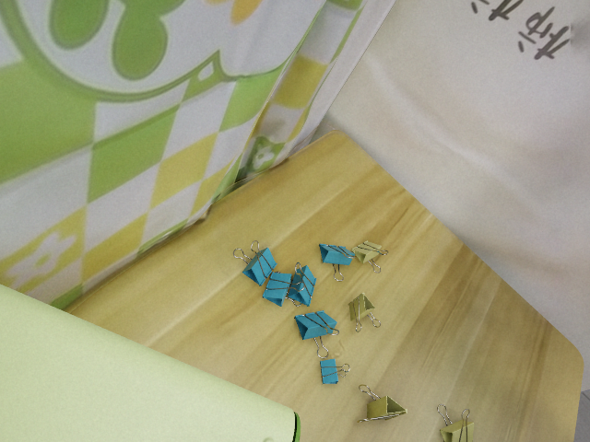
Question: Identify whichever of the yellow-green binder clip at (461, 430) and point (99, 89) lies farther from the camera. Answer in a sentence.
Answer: The yellow-green binder clip at (461, 430) sits farther back.

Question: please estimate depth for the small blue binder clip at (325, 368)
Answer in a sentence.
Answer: The camera is 497 mm from the small blue binder clip at (325, 368).

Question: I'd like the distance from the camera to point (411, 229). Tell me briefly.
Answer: 728 mm, roughly.

